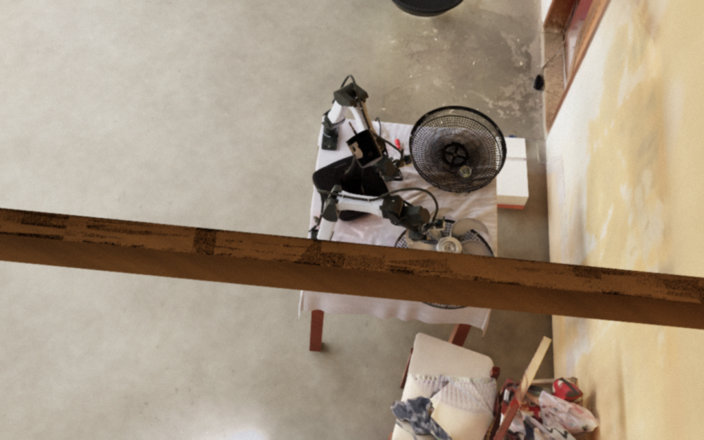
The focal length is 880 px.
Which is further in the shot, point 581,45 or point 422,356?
point 581,45

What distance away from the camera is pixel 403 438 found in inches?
144.64

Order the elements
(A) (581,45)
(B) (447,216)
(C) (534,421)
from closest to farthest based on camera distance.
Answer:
(C) (534,421)
(B) (447,216)
(A) (581,45)

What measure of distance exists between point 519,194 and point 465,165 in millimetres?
810

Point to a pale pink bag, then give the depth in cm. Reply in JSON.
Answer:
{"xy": [579, 425], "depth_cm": 354.4}

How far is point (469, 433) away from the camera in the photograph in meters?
3.677

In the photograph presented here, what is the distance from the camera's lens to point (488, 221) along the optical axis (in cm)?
381.5

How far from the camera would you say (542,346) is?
3.241m

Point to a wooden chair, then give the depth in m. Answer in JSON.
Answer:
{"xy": [438, 357], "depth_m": 3.861}

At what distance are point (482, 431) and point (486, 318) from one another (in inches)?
18.47

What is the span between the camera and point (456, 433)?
12.064 feet

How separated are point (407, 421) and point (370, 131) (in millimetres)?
1219

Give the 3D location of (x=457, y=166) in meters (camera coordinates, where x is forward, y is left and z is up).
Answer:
(3.923, -0.470, 0.237)

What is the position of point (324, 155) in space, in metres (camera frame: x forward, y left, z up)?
(3.941, 0.122, 0.291)

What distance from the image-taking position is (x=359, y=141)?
3.461m

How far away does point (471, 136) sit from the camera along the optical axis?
4045mm

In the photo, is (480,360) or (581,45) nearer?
(480,360)

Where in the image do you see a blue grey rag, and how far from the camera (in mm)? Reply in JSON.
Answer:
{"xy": [420, 414], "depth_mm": 3674}

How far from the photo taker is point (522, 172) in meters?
4.711

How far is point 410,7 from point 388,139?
1.604m
